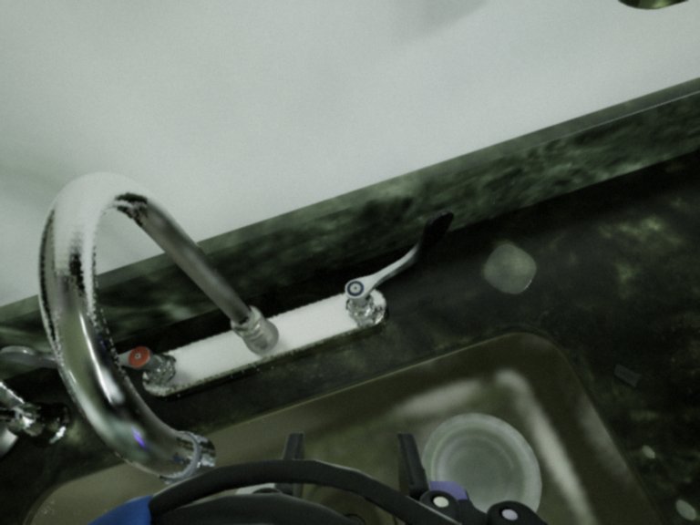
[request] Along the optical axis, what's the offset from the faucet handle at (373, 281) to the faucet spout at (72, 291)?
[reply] -0.243 metres.
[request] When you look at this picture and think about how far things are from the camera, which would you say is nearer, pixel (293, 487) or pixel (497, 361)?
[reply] Pixel (293, 487).
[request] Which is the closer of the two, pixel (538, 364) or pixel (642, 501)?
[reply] Pixel (642, 501).
